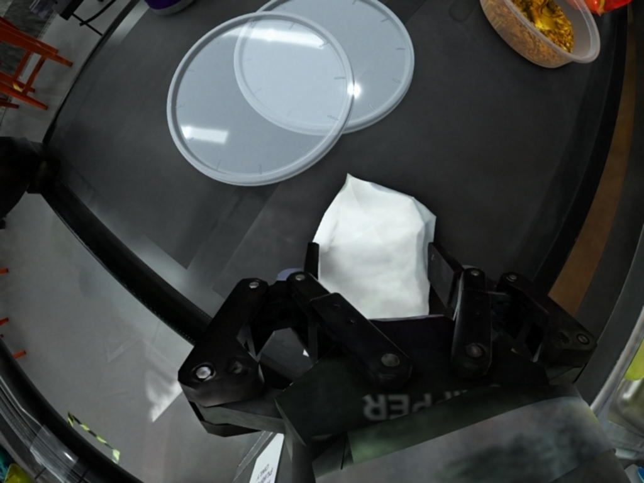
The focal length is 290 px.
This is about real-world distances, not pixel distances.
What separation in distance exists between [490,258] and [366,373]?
0.148 m

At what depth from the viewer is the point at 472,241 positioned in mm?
172

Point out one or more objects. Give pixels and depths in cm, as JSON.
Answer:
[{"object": "plastic lid", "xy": [285, 100], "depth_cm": 15.4}, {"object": "red stool", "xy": [40, 105], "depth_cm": 89.9}]

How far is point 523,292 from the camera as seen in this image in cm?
10.0

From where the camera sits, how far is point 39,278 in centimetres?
105.7

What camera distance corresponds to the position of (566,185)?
0.547 ft

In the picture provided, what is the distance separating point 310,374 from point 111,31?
0.301 meters

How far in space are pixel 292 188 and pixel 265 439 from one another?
896 millimetres

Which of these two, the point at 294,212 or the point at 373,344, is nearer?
the point at 373,344

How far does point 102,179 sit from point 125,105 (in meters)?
0.059

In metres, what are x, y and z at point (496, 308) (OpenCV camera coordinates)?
(0.080, 0.031, 0.113)

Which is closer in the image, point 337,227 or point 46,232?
point 337,227

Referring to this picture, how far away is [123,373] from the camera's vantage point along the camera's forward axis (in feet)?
3.582

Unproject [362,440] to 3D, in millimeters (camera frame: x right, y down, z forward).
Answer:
(7, 32, 38)

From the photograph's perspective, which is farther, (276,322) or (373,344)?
(276,322)

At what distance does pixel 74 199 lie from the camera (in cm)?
17.1

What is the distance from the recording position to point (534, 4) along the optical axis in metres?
0.137

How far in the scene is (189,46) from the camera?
0.162 m
